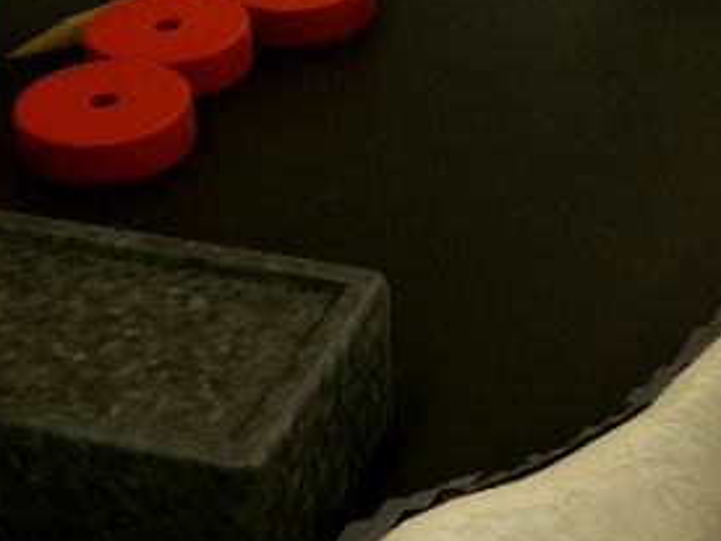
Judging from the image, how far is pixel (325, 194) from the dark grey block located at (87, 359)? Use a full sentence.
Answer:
The segment joining pixel (325, 194) and the dark grey block located at (87, 359) has a length of 100 mm.
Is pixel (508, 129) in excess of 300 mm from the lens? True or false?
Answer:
True
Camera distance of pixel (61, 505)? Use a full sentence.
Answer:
The distance between the lens and pixel (61, 505) is 260 mm.
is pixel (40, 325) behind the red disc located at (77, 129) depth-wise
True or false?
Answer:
False
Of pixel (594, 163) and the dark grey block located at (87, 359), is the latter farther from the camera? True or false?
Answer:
False
